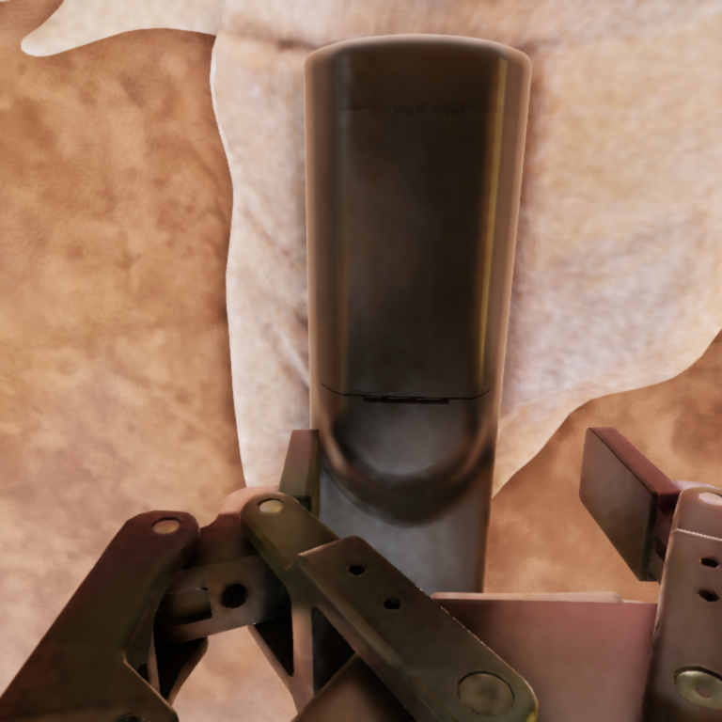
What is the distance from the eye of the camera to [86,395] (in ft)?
0.591

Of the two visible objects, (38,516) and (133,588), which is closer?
(133,588)

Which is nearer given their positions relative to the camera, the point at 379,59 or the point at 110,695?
the point at 110,695

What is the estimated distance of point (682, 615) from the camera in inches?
3.24

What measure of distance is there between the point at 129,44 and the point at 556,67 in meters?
0.109

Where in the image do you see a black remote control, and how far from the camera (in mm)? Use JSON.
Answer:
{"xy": [416, 503], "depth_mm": 165}

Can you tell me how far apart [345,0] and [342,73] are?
0.025m

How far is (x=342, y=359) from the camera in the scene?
0.479 ft

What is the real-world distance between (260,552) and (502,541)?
0.125 metres

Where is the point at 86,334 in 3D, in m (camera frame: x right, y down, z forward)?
(-0.078, -0.008, 0.177)

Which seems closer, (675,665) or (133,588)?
(675,665)

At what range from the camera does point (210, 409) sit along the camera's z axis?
186 millimetres

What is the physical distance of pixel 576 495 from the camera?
21.1cm

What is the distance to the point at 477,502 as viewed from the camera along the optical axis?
0.170 m

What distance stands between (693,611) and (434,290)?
79 millimetres

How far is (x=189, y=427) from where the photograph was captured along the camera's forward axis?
0.612 ft

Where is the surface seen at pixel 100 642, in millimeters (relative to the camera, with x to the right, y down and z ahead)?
(-35, 38, 83)

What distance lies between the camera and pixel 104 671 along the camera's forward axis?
0.257 feet
